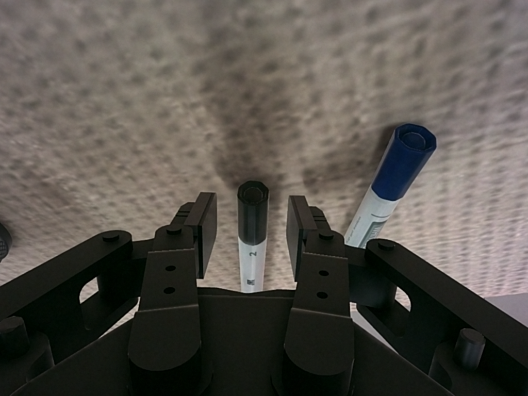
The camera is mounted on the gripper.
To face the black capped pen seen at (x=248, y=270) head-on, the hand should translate 0.4 centimeters left and 5.0 centimeters down.
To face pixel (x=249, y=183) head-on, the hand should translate 0.1 centimeters left and 1.2 centimeters up.
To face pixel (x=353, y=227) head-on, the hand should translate 5.1 centimeters right and 1.3 centimeters down.
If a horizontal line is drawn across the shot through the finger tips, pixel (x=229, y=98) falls above it.
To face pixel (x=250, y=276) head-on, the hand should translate 0.2 centimeters left and 5.7 centimeters down.
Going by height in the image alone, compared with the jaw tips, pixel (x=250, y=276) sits lower.
